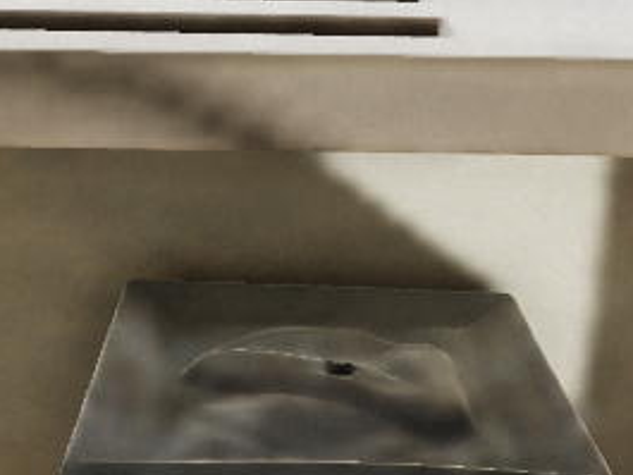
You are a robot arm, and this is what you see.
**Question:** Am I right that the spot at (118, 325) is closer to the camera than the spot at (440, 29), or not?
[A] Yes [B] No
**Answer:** B

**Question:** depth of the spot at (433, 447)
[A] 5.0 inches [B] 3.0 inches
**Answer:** A

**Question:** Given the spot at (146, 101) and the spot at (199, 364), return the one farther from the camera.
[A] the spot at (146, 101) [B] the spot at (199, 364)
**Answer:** B

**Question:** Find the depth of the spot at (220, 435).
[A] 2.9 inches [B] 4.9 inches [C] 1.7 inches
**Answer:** B

